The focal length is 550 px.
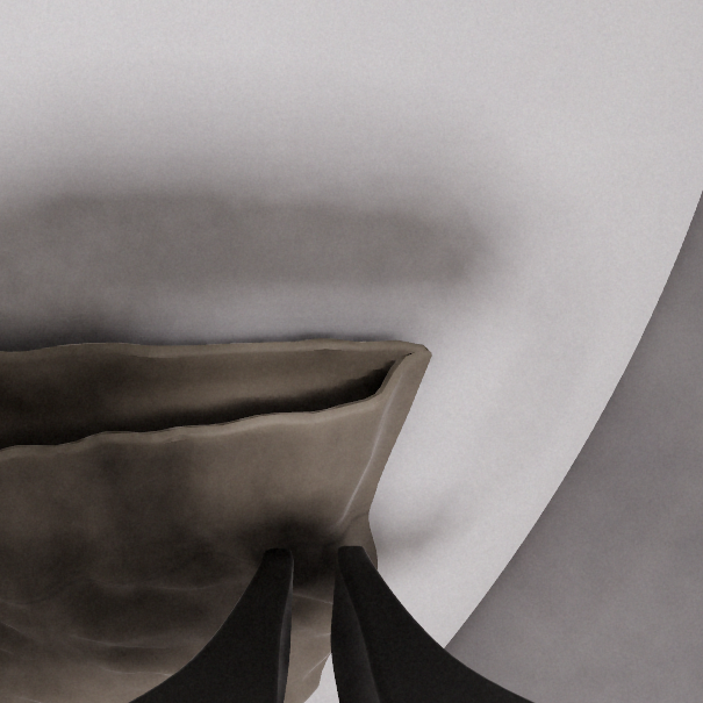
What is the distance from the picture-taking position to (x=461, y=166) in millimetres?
88

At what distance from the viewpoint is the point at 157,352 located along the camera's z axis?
7.8 cm

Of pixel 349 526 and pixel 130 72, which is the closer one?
pixel 130 72

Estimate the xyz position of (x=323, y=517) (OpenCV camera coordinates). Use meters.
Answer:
(-0.005, 0.031, 0.100)

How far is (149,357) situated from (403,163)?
49mm

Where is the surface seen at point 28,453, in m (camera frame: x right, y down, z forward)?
(-0.047, 0.014, 0.070)

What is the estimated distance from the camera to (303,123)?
0.241 feet

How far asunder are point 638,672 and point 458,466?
0.098 m

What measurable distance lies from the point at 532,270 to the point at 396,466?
0.177ft

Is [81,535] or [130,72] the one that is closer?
[130,72]

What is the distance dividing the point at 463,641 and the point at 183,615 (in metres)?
0.166

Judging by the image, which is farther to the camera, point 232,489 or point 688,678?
point 688,678

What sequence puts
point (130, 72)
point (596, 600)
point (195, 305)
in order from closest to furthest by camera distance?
point (130, 72) → point (195, 305) → point (596, 600)

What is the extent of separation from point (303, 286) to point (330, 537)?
0.178 feet

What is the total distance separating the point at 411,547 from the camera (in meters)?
0.152

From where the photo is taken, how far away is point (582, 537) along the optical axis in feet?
0.552

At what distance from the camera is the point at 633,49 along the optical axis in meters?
0.087

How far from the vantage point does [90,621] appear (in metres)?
0.098

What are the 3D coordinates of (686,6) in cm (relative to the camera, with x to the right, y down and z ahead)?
(7.3, -7.3, 8.5)

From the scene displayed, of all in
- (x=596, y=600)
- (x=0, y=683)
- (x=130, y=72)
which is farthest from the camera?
(x=596, y=600)

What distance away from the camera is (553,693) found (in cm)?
17.2

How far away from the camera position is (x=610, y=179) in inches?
4.05

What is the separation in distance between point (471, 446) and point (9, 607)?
114 millimetres
